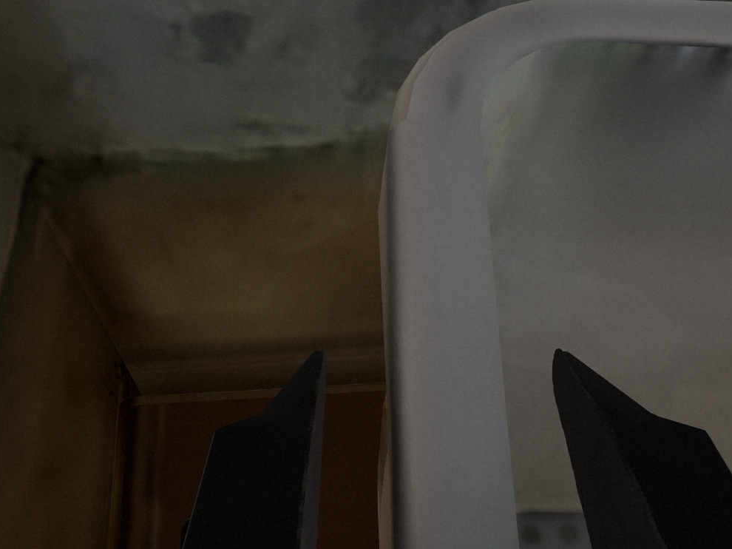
**Question:** So how far away from us is pixel x=12, y=477 in this picture? Give it in mm.
**Answer:** 334

**Question:** Which is farther out, pixel x=310, y=58 or pixel x=643, y=121?
**Answer:** pixel x=310, y=58

**Question:** What's the camera depth reading for pixel x=481, y=29? Give it in mm.
**Answer:** 165

